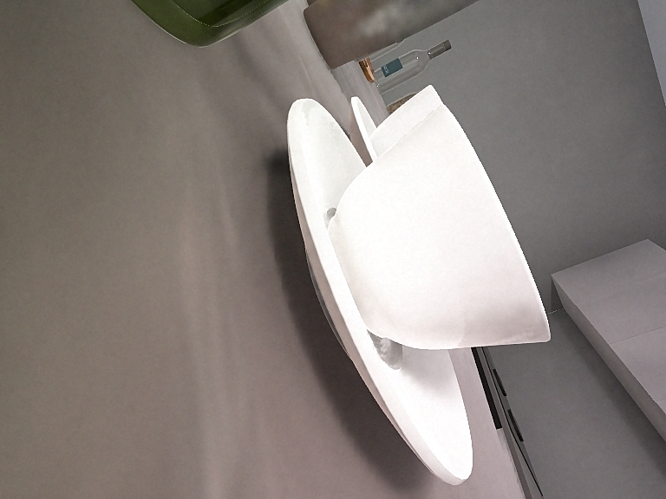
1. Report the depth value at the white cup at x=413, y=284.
13.0 cm.
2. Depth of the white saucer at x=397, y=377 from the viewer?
15.4 cm.
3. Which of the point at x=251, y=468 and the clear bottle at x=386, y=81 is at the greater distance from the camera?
The clear bottle at x=386, y=81.
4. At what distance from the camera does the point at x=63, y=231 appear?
6.2 cm.
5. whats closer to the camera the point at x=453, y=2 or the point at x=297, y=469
The point at x=297, y=469.
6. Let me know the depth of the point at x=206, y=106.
12.6 cm.
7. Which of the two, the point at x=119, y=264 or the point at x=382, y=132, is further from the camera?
The point at x=382, y=132.
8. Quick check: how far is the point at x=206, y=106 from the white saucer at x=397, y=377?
10.9 cm.
